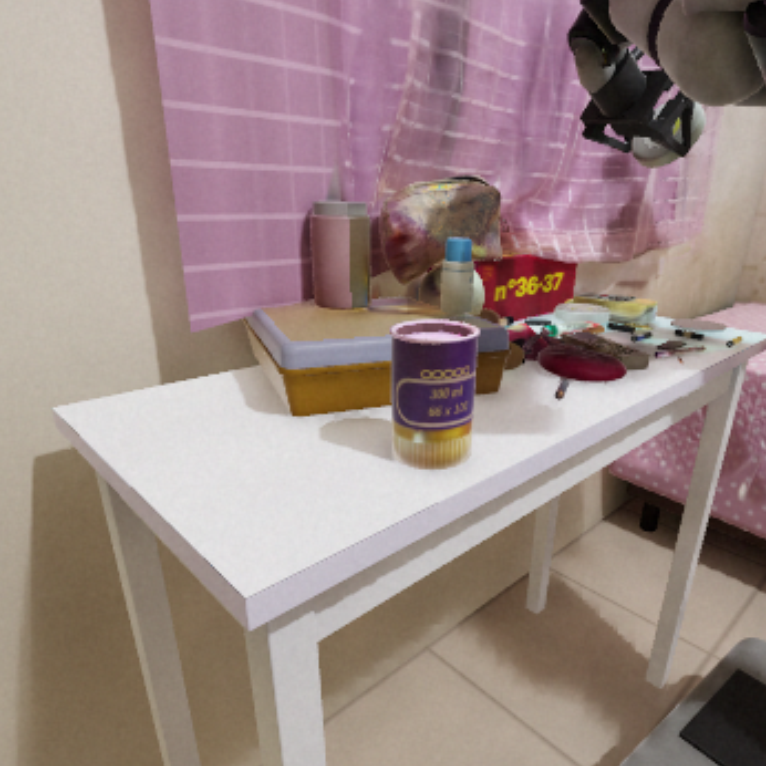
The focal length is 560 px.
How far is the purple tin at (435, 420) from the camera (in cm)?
44.0
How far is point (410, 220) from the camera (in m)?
0.730
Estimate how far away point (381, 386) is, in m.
0.544
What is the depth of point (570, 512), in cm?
158.4
